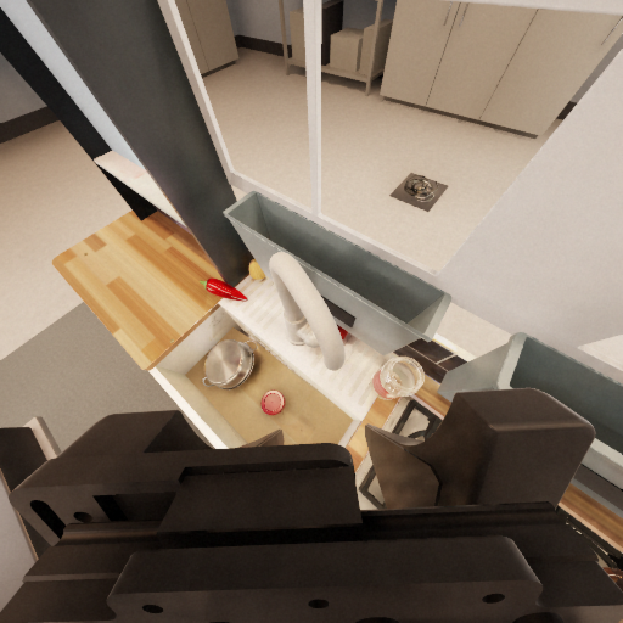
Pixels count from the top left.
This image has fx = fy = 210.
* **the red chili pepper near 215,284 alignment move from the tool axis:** 185 mm to the left and 41 mm up
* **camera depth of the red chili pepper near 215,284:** 385 mm
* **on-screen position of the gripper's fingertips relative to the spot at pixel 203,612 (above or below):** above
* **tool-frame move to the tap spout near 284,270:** 29 mm to the left, 104 mm up and 48 mm forward
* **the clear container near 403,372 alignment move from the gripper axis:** 119 mm to the right and 53 mm down
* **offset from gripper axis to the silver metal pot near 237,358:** 149 mm to the left and 94 mm down
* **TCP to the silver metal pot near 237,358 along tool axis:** 233 mm
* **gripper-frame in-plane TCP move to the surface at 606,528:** 333 mm to the right and 191 mm down
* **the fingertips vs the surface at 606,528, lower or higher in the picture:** higher
